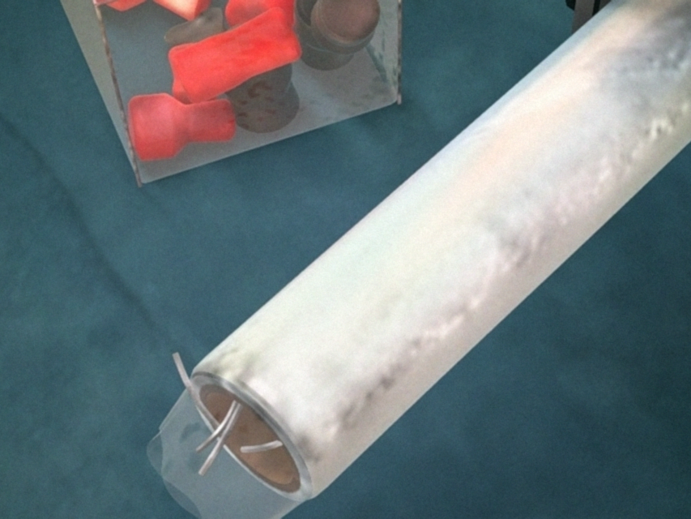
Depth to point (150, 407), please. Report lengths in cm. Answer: 53.1 centimeters
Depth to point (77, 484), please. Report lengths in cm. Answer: 51.9 centimeters
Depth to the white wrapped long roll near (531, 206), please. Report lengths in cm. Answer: 42.4 centimeters
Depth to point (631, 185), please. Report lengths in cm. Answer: 44.3 centimeters
